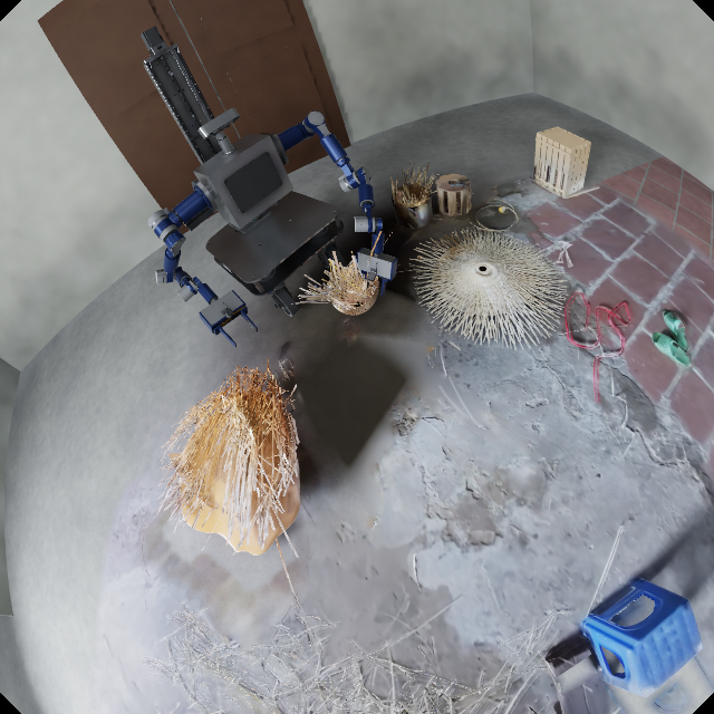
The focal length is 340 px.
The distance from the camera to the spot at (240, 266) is 1.33 m.
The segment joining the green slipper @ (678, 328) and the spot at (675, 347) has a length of 0.12 m.
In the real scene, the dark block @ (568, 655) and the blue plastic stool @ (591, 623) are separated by 0.13 m, point to point.
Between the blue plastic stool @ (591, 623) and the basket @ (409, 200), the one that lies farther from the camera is the basket.
